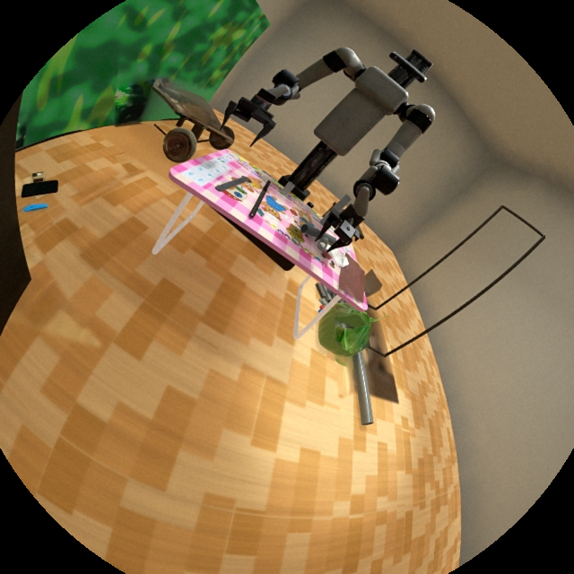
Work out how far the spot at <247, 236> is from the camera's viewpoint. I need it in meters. 0.911 m
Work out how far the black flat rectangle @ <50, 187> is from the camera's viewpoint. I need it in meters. 0.414 m
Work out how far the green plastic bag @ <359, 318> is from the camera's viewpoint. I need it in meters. 0.904 m
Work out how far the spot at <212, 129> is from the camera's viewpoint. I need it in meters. 0.902 m
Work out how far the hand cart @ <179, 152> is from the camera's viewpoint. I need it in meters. 0.947 m
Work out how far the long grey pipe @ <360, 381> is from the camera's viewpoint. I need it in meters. 0.837 m
